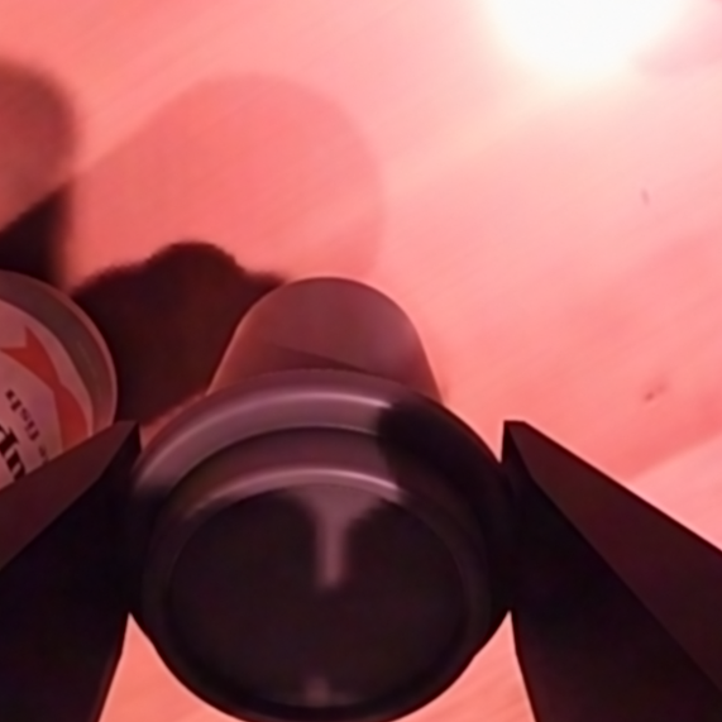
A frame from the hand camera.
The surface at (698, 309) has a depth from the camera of 8.7 inches.
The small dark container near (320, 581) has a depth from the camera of 3.1 inches.
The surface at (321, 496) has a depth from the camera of 3.0 inches.
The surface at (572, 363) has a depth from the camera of 8.8 inches.
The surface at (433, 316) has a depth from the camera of 8.6 inches.
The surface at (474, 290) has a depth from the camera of 8.6 inches.
